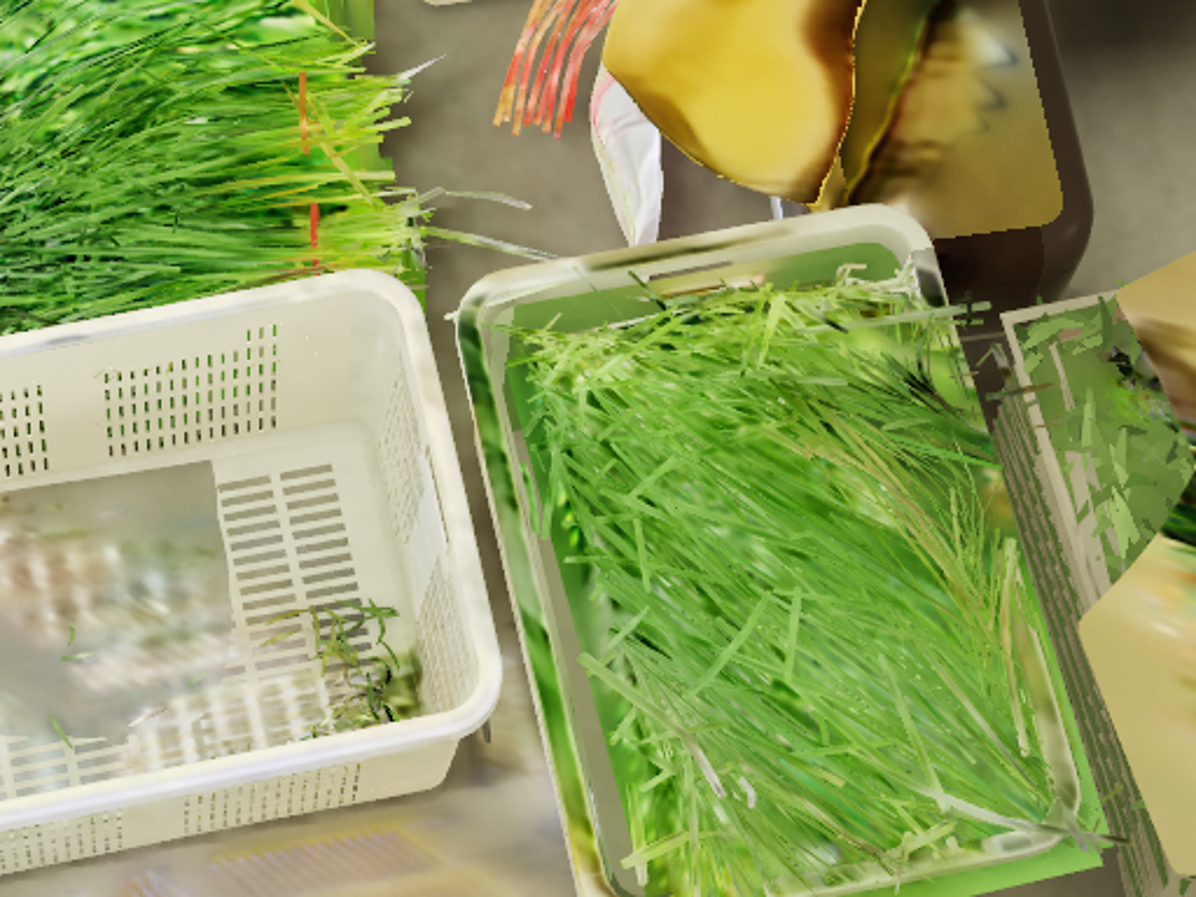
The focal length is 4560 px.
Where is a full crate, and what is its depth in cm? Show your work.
Pixel: (863, 603)
Edges: (518, 632), (1013, 520)
Size in pixels = √((1013 − 518)² + (632 − 520)²) = 508 px
Actual size ≈ 47.9 cm
Distance from the camera = focal length × actual size ÷ size in pixels = 4560 × 47.9 ÷ 508 = 430.0 cm
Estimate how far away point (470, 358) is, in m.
4.31
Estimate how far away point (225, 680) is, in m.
4.55
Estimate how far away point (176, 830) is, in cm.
443.6
